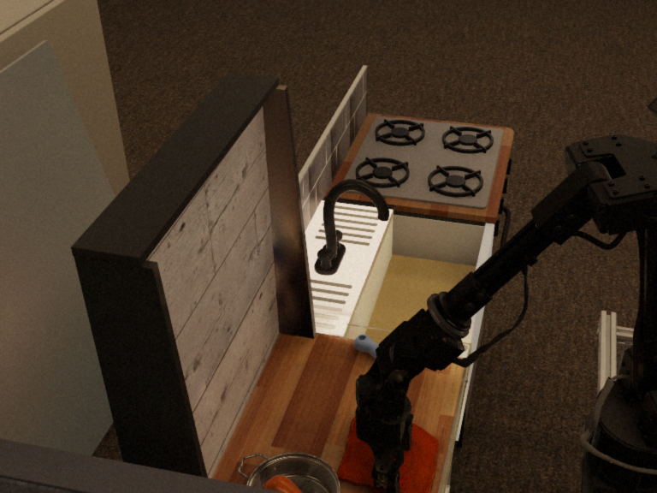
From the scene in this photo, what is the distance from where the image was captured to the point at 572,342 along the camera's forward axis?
73.91 inches

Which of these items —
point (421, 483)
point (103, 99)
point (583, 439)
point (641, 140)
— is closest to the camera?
point (641, 140)

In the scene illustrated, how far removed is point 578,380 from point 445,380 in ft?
2.752

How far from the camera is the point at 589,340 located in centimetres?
188.3

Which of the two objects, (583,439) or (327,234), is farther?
(327,234)

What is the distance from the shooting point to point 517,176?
246.7 cm

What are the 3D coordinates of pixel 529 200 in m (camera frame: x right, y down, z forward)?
(0.559, -0.127, 2.360)

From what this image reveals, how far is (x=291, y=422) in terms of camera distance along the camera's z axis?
3.256ft

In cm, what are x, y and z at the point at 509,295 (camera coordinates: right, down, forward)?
(43.1, 11.7, 201.8)

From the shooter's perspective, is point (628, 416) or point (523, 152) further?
point (523, 152)

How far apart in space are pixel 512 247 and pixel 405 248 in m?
0.674

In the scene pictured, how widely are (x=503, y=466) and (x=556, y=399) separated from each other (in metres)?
0.220

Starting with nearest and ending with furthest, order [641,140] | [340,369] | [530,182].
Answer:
[641,140]
[340,369]
[530,182]

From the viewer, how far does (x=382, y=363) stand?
0.798 meters

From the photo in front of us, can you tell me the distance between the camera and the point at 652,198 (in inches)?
25.36

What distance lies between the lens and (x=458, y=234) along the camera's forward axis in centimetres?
135.7

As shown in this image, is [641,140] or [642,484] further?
[642,484]

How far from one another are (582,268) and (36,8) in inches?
54.21

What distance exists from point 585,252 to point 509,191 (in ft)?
1.088

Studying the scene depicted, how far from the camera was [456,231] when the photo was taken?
1.356 metres

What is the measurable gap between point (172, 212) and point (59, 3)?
3.659ft

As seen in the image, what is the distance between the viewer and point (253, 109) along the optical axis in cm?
85.8

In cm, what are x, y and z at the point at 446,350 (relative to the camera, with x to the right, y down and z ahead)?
(10.4, 9.2, 74.9)
